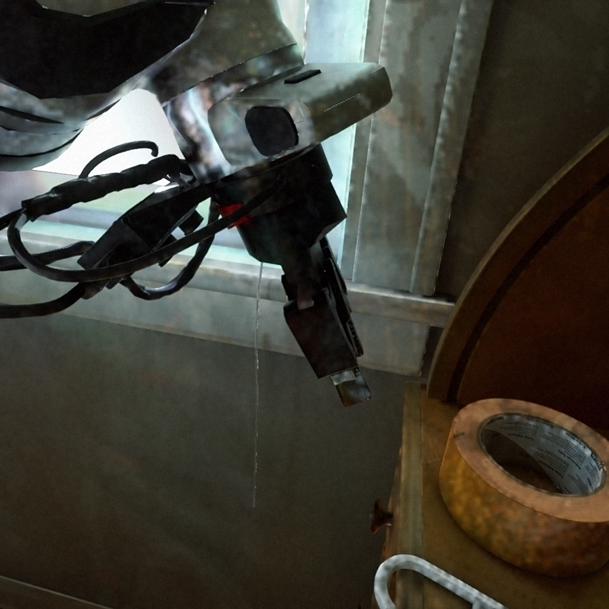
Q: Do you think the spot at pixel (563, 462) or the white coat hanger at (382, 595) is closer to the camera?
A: the white coat hanger at (382, 595)
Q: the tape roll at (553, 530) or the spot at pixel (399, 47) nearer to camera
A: the tape roll at (553, 530)
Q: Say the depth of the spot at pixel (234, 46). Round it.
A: 9 inches
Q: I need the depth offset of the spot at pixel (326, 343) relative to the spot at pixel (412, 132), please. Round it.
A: -5 inches
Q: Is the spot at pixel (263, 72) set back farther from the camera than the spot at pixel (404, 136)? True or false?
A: false
